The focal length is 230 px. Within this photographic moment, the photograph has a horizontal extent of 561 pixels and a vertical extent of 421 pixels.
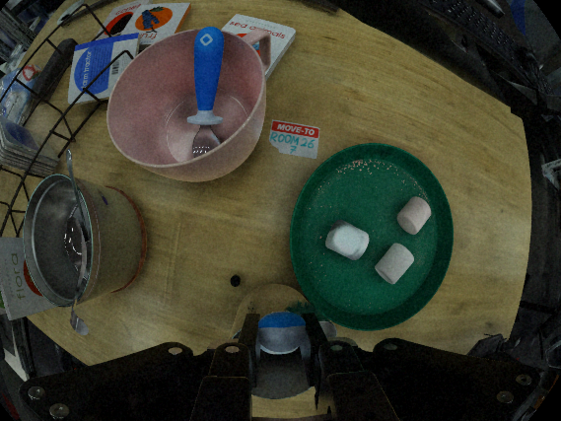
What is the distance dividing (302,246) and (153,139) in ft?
0.601

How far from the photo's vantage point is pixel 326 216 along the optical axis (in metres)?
0.217

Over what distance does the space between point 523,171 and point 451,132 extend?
0.214m

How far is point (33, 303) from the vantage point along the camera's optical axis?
0.442 ft

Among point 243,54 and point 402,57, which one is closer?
point 243,54

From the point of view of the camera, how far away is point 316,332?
0.086 metres

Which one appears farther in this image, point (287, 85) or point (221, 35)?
point (287, 85)

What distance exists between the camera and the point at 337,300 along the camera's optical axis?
8.28 inches

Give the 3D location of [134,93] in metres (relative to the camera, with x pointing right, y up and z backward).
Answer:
(-0.131, 0.106, -0.160)

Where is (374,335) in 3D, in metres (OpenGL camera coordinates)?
(0.104, -0.137, -0.213)

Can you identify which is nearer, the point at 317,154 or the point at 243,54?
the point at 243,54

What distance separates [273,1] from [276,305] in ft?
1.290

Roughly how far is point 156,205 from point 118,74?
181mm

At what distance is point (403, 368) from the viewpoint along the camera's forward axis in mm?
53

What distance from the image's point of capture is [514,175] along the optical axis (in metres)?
0.244

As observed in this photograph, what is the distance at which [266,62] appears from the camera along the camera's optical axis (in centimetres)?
19.1

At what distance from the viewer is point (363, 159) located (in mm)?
224
